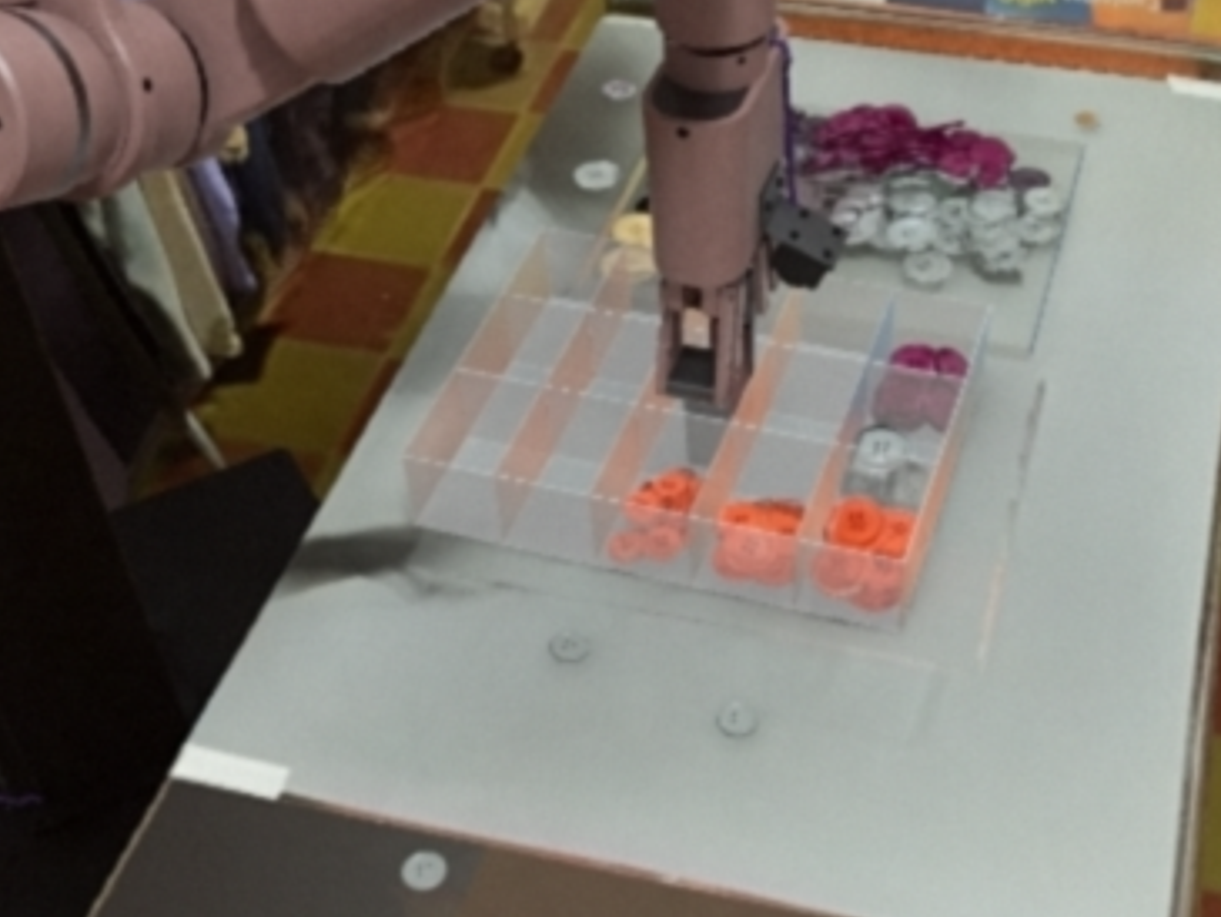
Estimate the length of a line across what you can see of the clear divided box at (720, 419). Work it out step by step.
Physical size ≈ 24.7 cm
Endpoints: (458, 361), (953, 471)
Size in the image = √((953 − 458)² + (471 − 361)²) = 507 px
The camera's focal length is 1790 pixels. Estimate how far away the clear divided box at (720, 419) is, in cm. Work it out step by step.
Distance from the camera = focal length × physical size ÷ size in the image = 1790 × 24.7 ÷ 507 = 87.2 cm
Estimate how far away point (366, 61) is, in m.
0.659
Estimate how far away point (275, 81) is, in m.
0.671
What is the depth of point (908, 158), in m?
0.982
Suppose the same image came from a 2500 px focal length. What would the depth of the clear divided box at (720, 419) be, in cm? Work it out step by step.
Distance from the camera = focal length × physical size ÷ size in the image = 2500 × 24.7 ÷ 507 = 121.8 cm
